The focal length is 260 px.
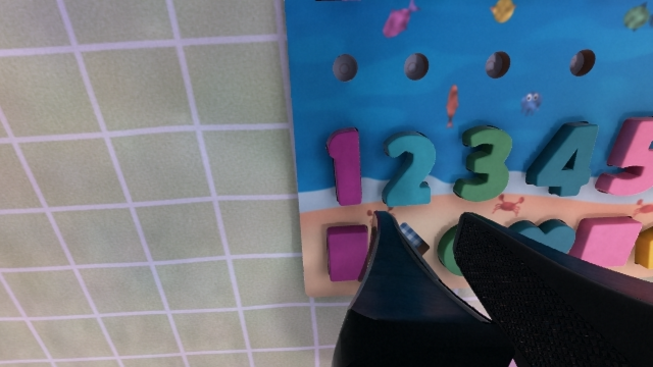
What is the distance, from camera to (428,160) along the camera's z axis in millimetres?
125

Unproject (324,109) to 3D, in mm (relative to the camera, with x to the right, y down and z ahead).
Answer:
(-1, -35, 122)

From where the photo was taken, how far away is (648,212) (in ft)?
0.476

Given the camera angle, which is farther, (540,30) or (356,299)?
(540,30)

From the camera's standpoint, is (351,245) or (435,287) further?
(351,245)

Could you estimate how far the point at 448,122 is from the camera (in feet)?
0.412

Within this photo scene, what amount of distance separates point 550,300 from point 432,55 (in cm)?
10.1

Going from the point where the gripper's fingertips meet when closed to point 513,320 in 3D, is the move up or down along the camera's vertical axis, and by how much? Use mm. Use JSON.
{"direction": "down", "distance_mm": 23}

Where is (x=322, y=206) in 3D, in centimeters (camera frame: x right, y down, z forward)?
(-0.2, 1.2, 13.8)

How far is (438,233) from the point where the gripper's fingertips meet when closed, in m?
0.043

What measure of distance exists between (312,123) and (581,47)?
0.126 metres

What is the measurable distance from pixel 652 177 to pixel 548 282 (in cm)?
12.8

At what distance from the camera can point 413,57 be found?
4.77 inches

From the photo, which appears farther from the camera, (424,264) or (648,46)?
(648,46)

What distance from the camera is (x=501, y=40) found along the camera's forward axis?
114 millimetres

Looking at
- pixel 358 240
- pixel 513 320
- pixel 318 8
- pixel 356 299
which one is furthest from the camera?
pixel 358 240

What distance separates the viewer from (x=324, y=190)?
0.136 metres

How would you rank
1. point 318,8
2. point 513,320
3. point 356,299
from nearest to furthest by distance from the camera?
point 356,299
point 513,320
point 318,8

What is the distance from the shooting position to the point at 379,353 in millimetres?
35

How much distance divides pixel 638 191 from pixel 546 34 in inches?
3.83

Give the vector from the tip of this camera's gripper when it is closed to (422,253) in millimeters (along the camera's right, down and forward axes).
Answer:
(16, 21, 40)

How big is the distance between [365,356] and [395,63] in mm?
116

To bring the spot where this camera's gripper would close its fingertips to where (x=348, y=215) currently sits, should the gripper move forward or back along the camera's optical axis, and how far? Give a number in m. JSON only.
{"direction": "forward", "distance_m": 0.030}

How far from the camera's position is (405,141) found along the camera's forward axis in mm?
122

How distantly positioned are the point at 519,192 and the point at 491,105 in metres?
0.052

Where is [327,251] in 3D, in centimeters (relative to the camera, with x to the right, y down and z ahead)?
(0.0, 3.9, 14.7)

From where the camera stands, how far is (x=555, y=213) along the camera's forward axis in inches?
5.66
